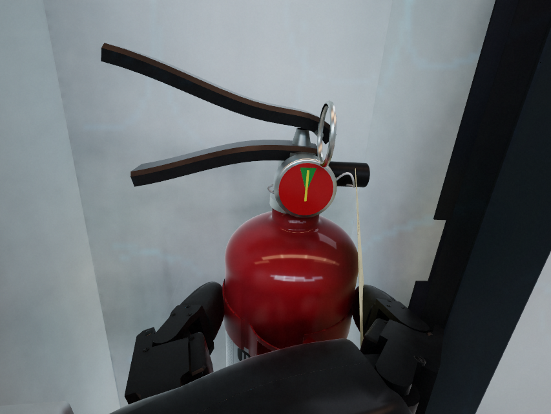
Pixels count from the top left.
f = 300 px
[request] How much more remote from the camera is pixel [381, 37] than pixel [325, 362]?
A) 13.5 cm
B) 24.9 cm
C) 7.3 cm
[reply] A
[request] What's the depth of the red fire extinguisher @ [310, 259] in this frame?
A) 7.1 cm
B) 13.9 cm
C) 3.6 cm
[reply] B
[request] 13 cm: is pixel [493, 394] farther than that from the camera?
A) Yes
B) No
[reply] A
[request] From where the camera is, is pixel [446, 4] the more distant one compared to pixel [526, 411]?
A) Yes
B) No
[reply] B
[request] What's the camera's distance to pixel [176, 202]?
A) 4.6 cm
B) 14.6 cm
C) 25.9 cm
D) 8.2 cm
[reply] C
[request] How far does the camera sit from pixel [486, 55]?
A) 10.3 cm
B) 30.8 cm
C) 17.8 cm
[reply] A
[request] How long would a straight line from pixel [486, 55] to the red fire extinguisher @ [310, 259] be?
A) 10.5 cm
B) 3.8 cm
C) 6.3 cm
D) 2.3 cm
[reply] A
